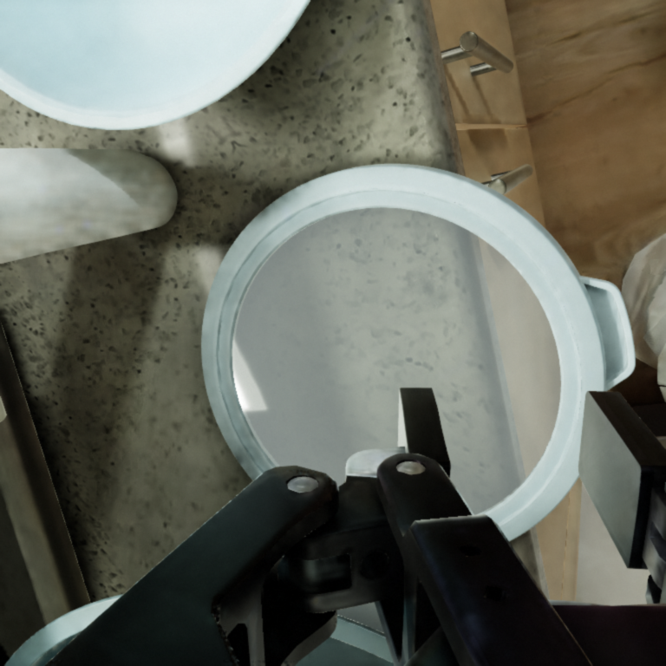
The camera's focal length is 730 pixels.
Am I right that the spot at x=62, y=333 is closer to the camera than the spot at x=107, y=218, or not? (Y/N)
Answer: N.
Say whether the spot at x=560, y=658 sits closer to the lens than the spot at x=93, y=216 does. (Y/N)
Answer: Y.
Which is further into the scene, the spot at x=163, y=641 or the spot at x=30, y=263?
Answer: The spot at x=30, y=263.
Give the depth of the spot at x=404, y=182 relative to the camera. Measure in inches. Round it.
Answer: Approx. 12 inches.
